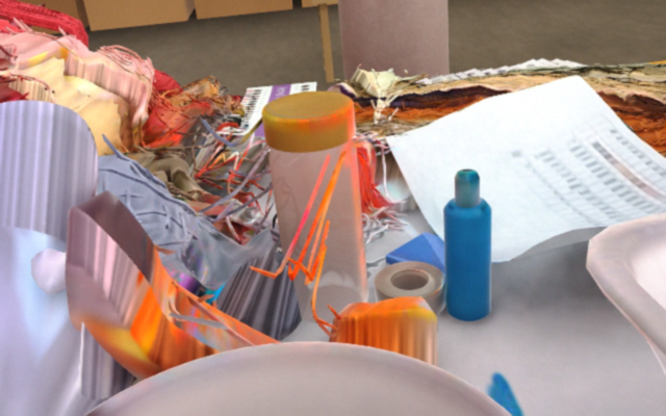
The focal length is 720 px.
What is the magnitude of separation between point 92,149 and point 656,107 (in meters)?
0.59

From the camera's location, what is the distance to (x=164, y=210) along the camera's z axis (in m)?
0.37

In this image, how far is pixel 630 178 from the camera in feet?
1.98

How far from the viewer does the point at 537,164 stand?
0.64 meters

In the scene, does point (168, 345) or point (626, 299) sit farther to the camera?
point (168, 345)

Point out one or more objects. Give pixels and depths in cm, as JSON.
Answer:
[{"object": "small blue bottle", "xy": [476, 238], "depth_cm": 44.6}]

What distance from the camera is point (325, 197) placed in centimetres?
41.6

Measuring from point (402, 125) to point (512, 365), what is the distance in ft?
1.03

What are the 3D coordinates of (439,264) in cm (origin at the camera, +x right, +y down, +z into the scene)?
(7.8, 4.1, 52.9)

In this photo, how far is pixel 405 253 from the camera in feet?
1.80

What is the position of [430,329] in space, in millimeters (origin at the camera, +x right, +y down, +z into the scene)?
(54, 68, 405)

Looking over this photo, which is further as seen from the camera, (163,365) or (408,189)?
(408,189)

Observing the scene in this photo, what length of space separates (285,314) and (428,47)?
625mm

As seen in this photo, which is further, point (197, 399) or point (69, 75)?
point (69, 75)

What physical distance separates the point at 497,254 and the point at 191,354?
280 millimetres

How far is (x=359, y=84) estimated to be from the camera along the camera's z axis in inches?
30.28

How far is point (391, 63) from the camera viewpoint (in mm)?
1003

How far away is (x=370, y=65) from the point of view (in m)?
1.01
